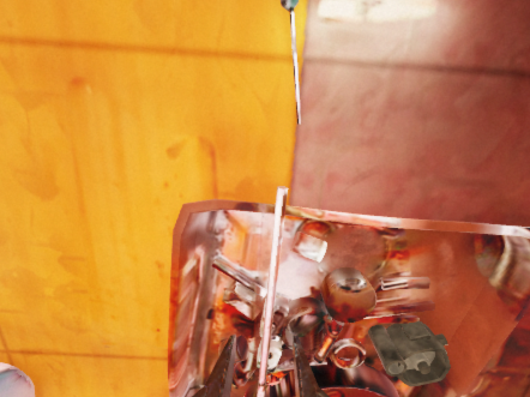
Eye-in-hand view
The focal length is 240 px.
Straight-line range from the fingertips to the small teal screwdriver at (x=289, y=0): 7.8 in.
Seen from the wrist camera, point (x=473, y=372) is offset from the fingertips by 7.2 in to the right.
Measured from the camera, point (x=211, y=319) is 9.4 in away.
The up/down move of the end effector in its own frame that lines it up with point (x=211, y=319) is 3.4 in down.
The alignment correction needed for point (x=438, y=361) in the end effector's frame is 6.0 in to the right and 4.0 in down.
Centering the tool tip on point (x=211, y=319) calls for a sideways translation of 2.2 in to the left.
